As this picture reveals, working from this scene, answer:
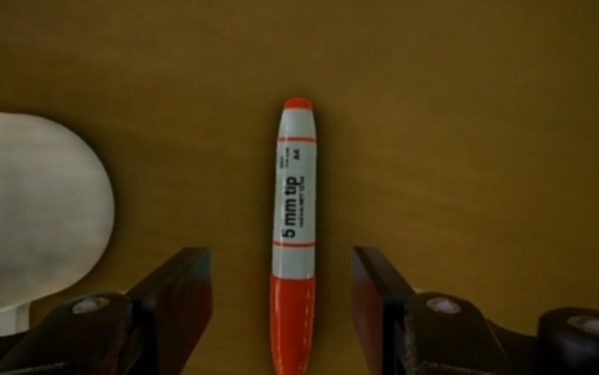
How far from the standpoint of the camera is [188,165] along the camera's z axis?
0.542 ft

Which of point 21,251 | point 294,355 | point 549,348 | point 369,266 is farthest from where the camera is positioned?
point 294,355

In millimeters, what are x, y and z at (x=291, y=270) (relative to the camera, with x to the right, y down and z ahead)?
(-4, 40, 151)

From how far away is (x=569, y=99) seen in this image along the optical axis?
167 millimetres

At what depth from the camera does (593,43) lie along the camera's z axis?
0.543ft

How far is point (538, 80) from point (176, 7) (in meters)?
0.193

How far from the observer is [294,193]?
0.495 feet

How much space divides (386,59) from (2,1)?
19.8 cm

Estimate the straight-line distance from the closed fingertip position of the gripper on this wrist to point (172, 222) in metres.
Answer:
0.092

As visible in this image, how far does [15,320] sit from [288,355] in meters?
0.133

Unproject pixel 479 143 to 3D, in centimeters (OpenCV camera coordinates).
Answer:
(9.6, -2.3, 16.7)

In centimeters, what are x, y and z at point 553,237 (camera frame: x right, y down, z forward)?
(13.8, 2.7, 17.1)

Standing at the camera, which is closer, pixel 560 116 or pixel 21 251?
pixel 21 251

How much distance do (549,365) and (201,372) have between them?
0.171 m

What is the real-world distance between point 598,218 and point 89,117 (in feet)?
0.906

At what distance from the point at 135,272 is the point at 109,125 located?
3.07 inches

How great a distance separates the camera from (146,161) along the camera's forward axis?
16.5cm

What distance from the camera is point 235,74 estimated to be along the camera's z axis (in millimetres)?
163

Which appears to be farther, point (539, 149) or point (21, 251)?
point (539, 149)

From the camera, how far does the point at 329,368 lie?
172mm

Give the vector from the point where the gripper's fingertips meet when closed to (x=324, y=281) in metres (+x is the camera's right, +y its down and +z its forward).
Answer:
(0.019, 0.023, 0.071)

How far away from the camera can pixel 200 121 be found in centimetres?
16.4

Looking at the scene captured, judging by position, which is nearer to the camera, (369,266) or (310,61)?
(369,266)

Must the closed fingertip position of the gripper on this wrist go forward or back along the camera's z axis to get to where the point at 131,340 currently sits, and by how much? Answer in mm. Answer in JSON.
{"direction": "back", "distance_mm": 45}

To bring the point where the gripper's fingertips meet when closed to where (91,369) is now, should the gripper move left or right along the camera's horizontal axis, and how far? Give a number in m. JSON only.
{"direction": "left", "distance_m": 0.018}

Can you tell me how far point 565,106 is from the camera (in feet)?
0.548

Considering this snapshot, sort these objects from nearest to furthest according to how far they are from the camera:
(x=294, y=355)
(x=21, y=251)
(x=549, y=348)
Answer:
(x=549, y=348), (x=21, y=251), (x=294, y=355)
